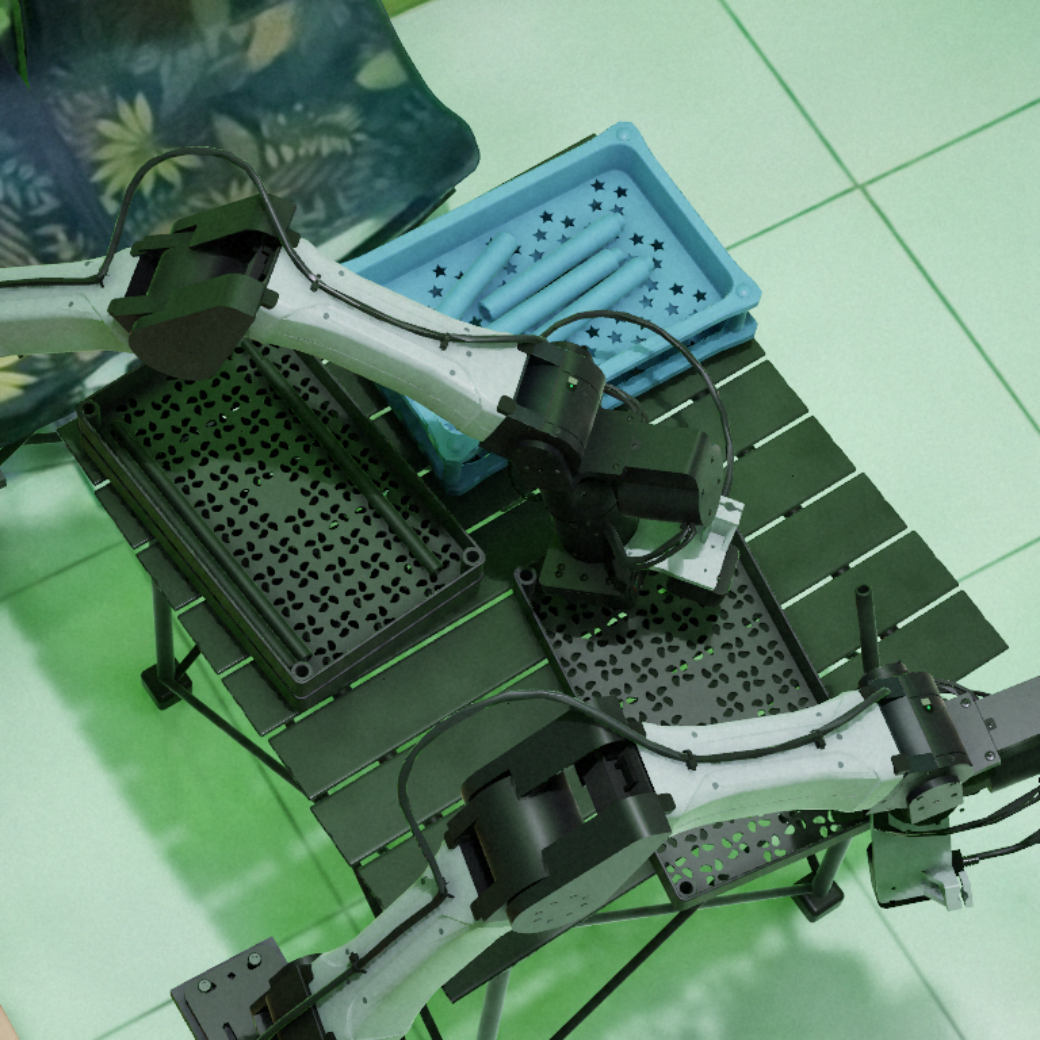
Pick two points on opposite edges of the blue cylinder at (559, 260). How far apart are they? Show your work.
Actual span ≈ 13.6 cm
Opposite edges: (481, 315), (622, 217)
Span in the image = √((622 − 481)² + (315 − 217)²) = 172 px
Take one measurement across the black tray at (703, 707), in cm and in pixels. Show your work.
Actual span ≈ 18.3 cm
Opposite edges: (544, 653), (786, 616)
Span in the image = √((786 − 544)² + (653 − 616)²) = 245 px
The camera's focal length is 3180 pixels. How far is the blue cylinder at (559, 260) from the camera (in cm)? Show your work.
Depth = focal length × actual span ÷ span in the image = 3180 × 13.6 ÷ 172 = 251.4 cm
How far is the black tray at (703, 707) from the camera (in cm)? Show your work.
Depth = focal length × actual span ÷ span in the image = 3180 × 18.3 ÷ 245 = 237.5 cm
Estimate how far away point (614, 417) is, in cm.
215.6
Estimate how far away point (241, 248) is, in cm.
212.7
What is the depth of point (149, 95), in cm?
287.0
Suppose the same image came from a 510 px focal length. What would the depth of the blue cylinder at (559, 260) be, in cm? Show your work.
Depth = focal length × actual span ÷ span in the image = 510 × 13.6 ÷ 172 = 40.3 cm
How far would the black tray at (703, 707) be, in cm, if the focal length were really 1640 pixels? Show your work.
Depth = focal length × actual span ÷ span in the image = 1640 × 18.3 ÷ 245 = 122.5 cm
